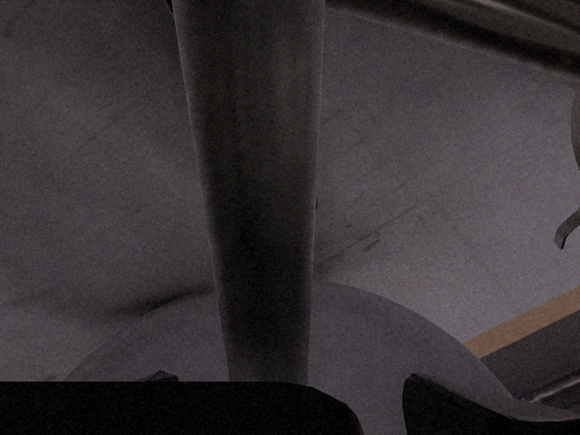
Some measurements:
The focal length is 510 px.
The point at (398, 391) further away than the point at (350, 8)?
yes
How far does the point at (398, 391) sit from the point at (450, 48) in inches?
about 5.4 inches
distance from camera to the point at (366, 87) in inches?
about 7.3 inches
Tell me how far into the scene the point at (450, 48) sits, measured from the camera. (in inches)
about 7.2 inches
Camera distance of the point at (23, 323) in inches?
about 9.3 inches
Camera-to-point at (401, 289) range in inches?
about 12.1 inches
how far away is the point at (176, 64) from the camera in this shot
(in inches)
about 6.3 inches
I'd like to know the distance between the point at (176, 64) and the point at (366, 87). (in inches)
about 2.7 inches
